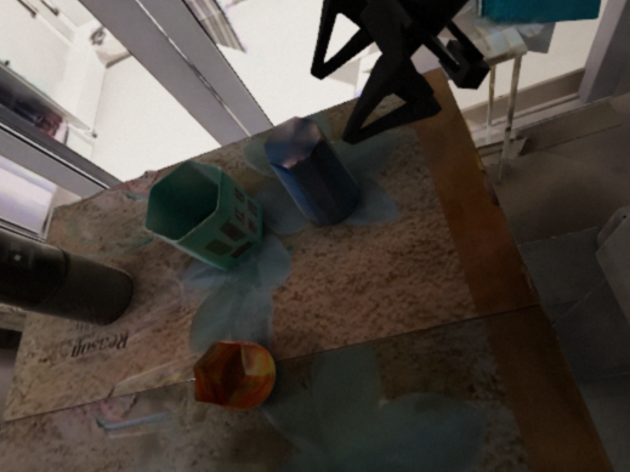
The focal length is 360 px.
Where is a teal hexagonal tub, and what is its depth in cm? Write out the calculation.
Position in the image: (233, 229)
Opposite edges: (155, 184), (261, 242)
Apparent size = sqrt((261 - 155)^2 + (242 - 184)^2) = 121 px
Physical size ≈ 14.1 cm
Distance from the camera = focal length * physical size / apparent size = 360 * 14.1 / 121 = 42.0 cm
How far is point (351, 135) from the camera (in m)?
0.302
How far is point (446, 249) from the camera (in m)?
0.382
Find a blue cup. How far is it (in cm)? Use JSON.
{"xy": [305, 154], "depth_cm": 33.9}
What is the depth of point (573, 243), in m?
0.834
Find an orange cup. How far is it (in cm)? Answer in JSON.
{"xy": [231, 384], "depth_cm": 39.3}
